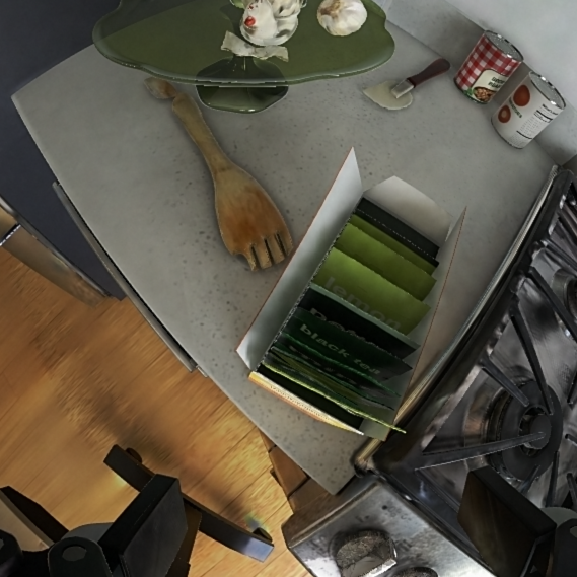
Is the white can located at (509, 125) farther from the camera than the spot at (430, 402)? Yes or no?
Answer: Yes.
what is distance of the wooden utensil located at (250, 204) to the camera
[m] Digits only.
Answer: 0.306
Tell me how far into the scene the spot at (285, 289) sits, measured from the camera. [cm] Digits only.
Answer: 16.0
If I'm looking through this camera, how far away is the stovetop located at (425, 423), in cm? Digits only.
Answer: 23.5
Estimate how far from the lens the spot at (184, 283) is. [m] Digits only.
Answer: 0.285
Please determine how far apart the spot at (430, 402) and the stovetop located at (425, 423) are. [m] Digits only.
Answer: 0.021
